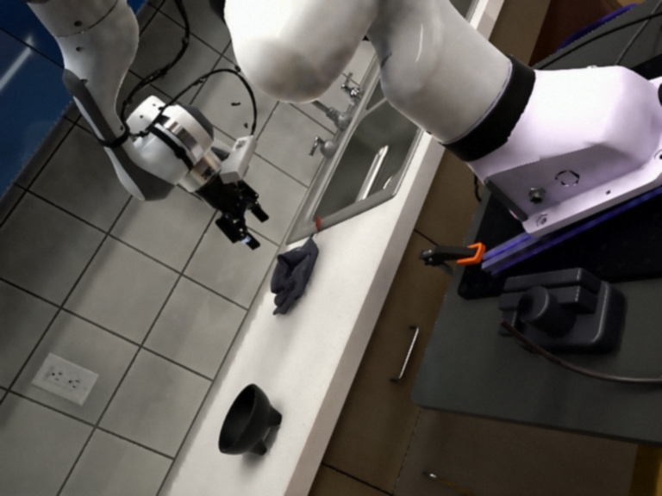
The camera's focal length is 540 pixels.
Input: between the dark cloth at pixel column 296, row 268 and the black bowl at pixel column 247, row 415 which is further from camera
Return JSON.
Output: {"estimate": "dark cloth"}
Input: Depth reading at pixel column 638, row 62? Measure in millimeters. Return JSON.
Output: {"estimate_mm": 686}
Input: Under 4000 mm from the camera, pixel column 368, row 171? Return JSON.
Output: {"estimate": true}
